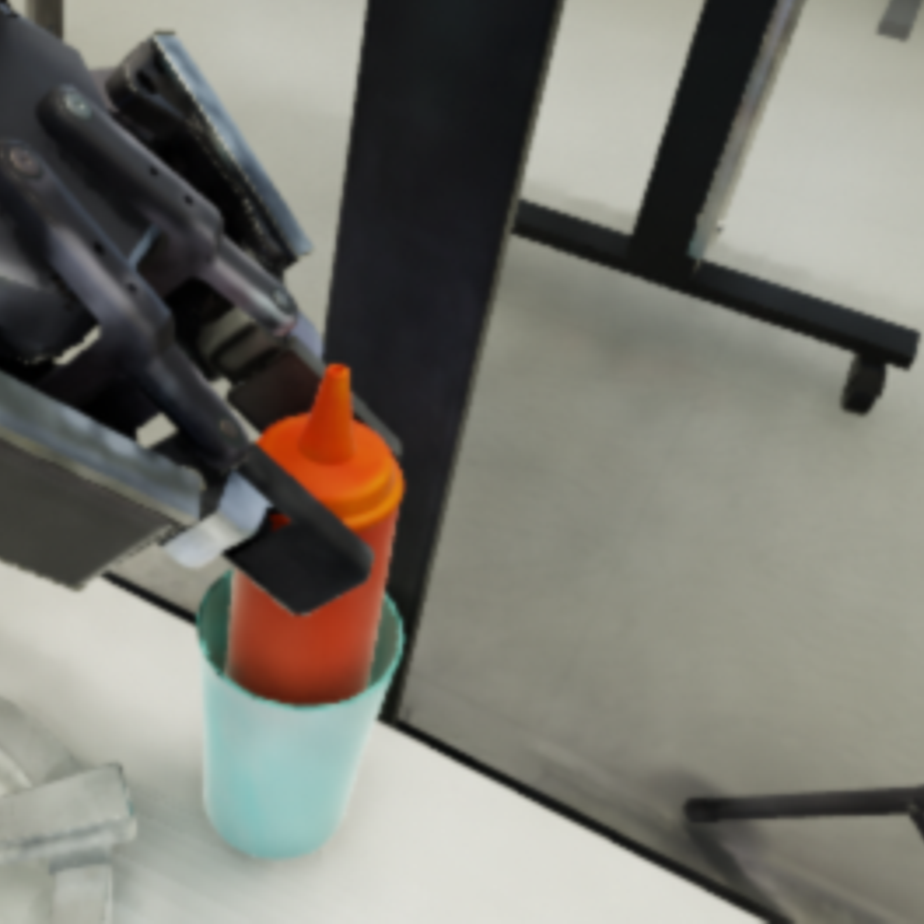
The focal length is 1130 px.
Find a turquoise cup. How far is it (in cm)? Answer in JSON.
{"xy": [278, 750], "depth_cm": 25.5}
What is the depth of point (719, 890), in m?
0.70
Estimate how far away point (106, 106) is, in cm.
24.2
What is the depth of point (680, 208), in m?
1.29
